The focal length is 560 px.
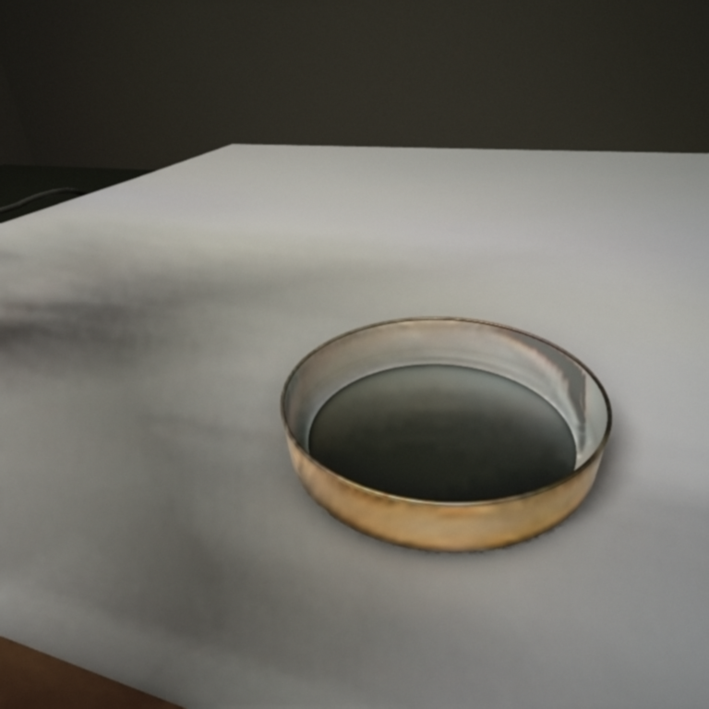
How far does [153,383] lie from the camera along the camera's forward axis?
16.6cm

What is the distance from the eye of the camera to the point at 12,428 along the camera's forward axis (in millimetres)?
150

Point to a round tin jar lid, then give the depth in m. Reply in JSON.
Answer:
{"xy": [379, 417], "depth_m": 0.145}

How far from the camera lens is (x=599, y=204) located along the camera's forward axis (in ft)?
0.982

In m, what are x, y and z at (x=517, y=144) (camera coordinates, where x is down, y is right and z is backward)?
(-0.624, 0.484, -1.678)

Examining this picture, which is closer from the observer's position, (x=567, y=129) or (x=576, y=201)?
(x=576, y=201)

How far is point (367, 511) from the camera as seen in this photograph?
108 millimetres

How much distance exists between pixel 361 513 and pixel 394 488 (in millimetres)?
16

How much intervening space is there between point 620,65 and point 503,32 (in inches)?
12.72

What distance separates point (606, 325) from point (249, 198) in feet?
0.770

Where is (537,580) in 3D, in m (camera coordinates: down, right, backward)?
(0.041, 0.033, -0.102)

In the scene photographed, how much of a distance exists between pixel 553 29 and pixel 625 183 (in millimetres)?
1452

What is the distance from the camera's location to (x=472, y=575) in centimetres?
10.4

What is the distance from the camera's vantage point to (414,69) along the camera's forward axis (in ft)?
5.502

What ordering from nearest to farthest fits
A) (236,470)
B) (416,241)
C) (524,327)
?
(236,470), (524,327), (416,241)

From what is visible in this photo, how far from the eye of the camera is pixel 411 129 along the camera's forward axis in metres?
1.765

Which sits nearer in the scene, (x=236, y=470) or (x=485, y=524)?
(x=485, y=524)

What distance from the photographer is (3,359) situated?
0.602 feet
